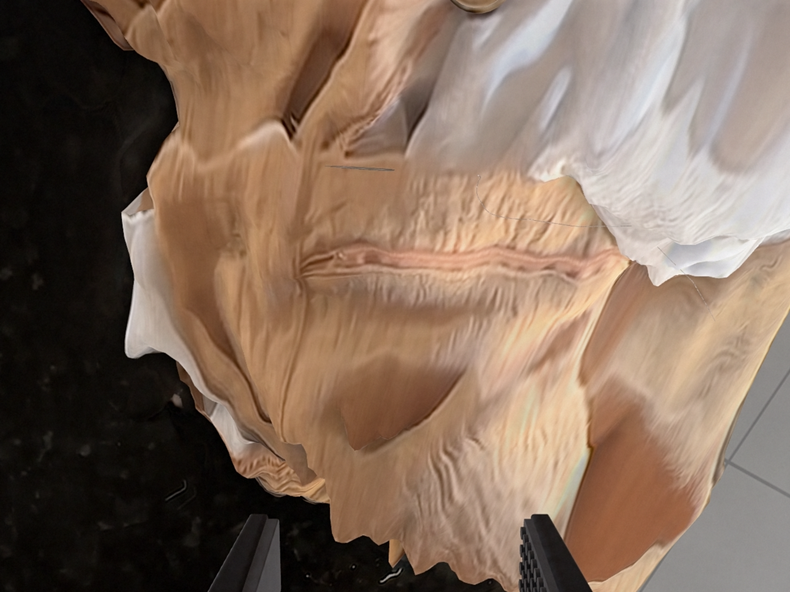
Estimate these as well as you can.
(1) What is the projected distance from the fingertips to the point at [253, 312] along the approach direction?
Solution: approximately 5.3 centimeters
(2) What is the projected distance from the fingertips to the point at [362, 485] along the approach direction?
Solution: approximately 3.4 centimeters
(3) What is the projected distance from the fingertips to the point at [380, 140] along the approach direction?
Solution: approximately 3.9 centimeters
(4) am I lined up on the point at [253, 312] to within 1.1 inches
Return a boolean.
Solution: false
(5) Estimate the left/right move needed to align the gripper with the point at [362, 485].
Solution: 1.1 centimeters to the left
